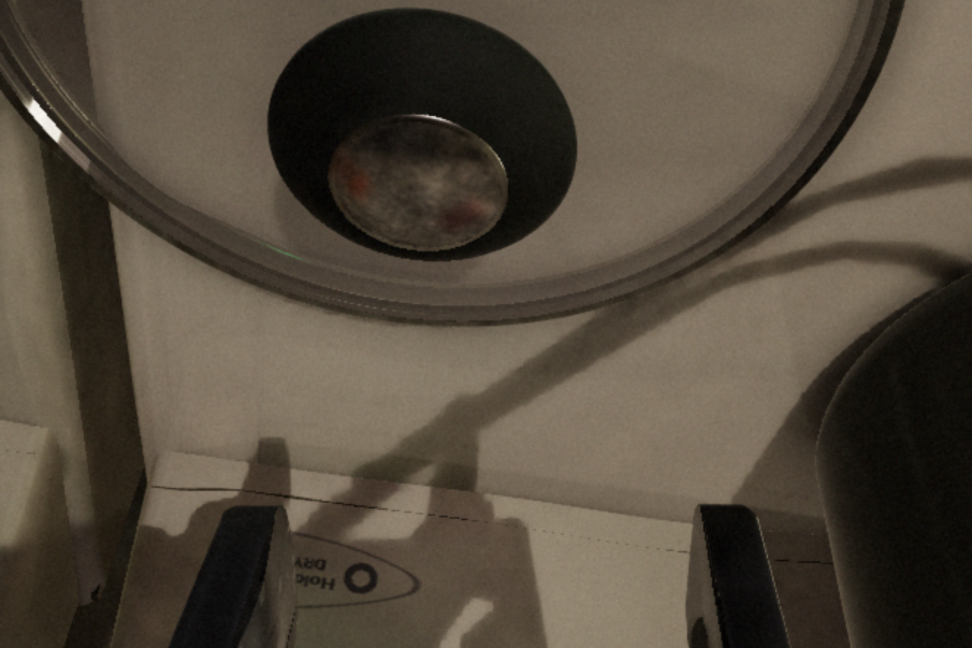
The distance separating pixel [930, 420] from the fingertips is one hundred fifty-four millimetres.
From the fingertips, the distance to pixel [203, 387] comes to two hundred six millimetres.
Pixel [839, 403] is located one hundred seventy-nine millimetres from the end effector's fingertips.
